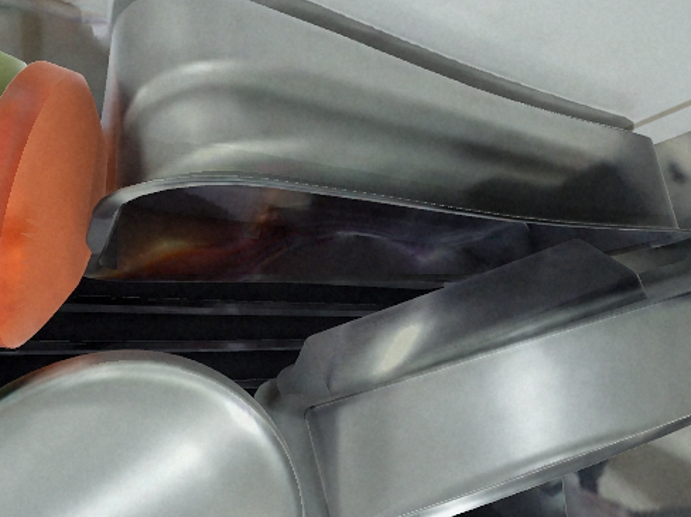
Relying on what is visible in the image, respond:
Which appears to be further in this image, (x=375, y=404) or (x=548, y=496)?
(x=548, y=496)

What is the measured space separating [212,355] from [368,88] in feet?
0.768

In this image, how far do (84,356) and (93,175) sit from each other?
0.062 metres

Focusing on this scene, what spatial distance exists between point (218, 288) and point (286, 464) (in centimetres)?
19.1

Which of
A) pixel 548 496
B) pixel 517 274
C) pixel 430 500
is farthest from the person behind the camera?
pixel 548 496

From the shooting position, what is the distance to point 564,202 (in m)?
0.239

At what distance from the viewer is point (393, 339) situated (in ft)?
0.809

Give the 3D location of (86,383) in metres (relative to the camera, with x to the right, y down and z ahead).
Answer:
(-0.083, 0.041, 0.174)

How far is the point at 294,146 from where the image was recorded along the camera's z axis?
6.54 inches

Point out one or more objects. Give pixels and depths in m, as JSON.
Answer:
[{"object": "loaf tin", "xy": [387, 335], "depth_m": 0.250}, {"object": "rectangular metal pan", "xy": [615, 391], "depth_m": 0.226}, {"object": "orange bowl", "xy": [54, 194], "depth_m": 0.157}]

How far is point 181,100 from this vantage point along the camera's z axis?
159 mm

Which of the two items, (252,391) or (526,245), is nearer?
(252,391)

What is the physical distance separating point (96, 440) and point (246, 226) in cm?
17.0

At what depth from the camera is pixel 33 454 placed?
163mm

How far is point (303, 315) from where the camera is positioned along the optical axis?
15.68 inches

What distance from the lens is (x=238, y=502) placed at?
19.0 cm

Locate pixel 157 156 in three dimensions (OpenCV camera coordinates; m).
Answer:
(-0.054, -0.030, 0.157)

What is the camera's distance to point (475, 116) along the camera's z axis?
22.1 cm
